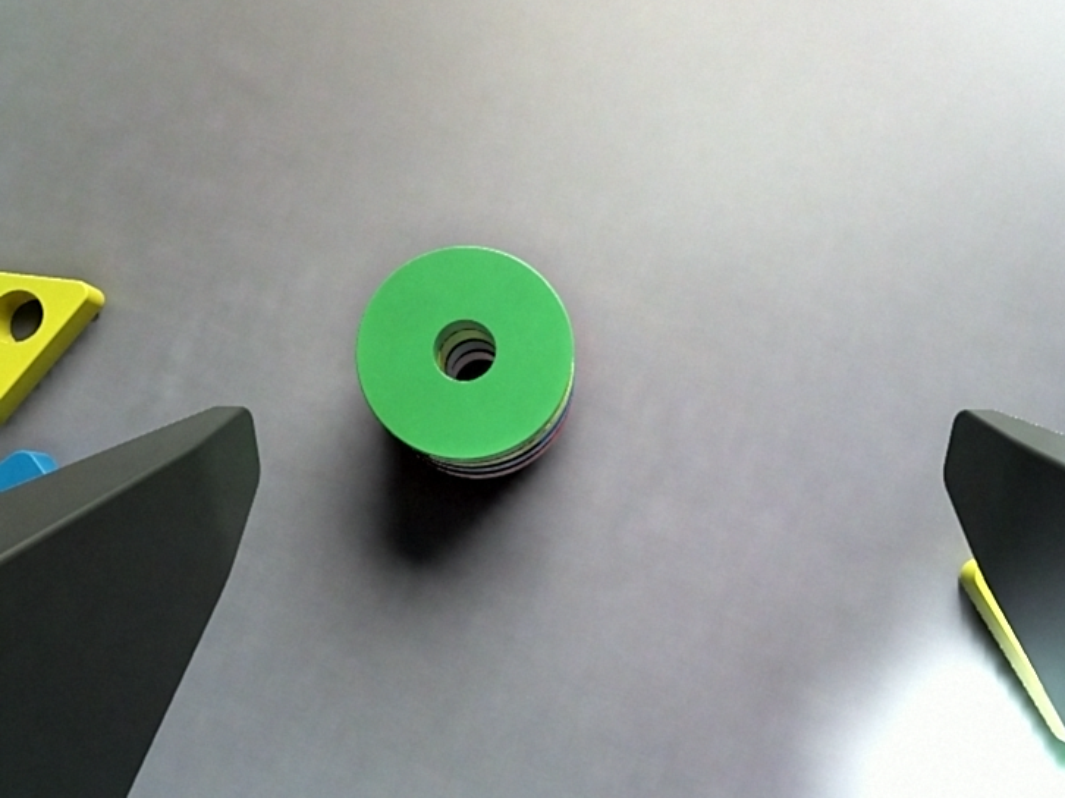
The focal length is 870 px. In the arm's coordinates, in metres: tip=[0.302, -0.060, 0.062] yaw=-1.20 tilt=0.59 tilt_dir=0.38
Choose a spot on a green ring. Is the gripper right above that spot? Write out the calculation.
Green ring: at (432, 302)
Going straight down, the gripper lands at: (584, 483)
Error right in the image ~ -0.032 m
Error up in the image ~ 0.035 m
Image right, in the arm's axes = (cos(yaw), sin(yaw)) = (cos(-1.20), sin(-1.20)) = (0.362, -0.932)
Image up, in the arm's axes = (-sin(yaw), cos(yaw)) = (0.932, 0.362)
Move = error right * image right + error up * image up = -0.032 * (0.362, -0.932) + 0.035 * (0.932, 0.362) = (0.021, 0.042) m
Goal = tip + move = (0.302, -0.060) + (0.021, 0.042) = (0.323, -0.018) m
Distance to move = sqrt(0.021**2 + 0.042**2) = 0.047 m
Lined up (within 0.02 m)? 0.047 >= 0.02, so no
